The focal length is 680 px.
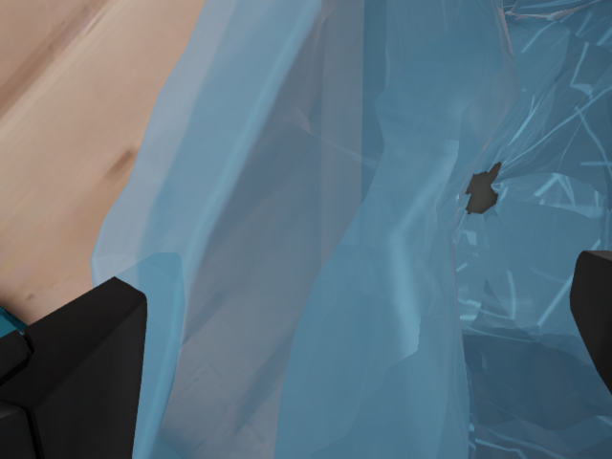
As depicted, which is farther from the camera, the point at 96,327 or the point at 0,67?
the point at 0,67

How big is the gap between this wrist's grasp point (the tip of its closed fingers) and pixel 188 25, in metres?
0.20

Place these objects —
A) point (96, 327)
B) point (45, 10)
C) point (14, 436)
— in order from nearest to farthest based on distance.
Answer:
1. point (14, 436)
2. point (96, 327)
3. point (45, 10)

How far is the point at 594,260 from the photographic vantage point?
10.3 centimetres

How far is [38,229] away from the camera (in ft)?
0.95

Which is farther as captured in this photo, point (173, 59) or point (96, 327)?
point (173, 59)

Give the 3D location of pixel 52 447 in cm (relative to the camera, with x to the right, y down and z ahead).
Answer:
(-2.5, 2.1, 6.7)

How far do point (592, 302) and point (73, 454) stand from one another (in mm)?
76

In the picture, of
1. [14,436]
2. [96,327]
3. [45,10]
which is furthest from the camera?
[45,10]

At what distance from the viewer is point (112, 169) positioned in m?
0.29

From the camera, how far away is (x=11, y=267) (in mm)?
290

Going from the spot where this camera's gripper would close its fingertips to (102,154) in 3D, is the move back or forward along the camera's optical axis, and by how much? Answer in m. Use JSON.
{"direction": "forward", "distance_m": 0.174}

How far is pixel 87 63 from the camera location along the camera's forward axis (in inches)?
11.10

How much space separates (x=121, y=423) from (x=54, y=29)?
236 millimetres

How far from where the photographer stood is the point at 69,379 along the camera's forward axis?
0.228 feet

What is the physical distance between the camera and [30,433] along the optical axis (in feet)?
0.21

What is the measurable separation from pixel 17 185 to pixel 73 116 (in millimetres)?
38

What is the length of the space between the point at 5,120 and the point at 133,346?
22.8 centimetres

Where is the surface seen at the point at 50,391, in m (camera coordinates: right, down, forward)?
(-0.025, 0.016, 0.066)

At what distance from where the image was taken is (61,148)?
285 millimetres

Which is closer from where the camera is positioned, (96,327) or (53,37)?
(96,327)

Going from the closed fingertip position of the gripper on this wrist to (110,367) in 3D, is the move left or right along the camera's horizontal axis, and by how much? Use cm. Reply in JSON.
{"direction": "left", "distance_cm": 3.5}

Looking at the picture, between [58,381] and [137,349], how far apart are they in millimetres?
20

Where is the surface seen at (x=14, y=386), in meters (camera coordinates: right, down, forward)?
(-0.028, 0.015, 0.067)

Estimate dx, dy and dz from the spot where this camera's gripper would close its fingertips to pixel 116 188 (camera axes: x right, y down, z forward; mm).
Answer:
(-93, -27, 176)

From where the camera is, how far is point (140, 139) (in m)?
0.29

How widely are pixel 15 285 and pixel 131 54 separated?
4.32 inches
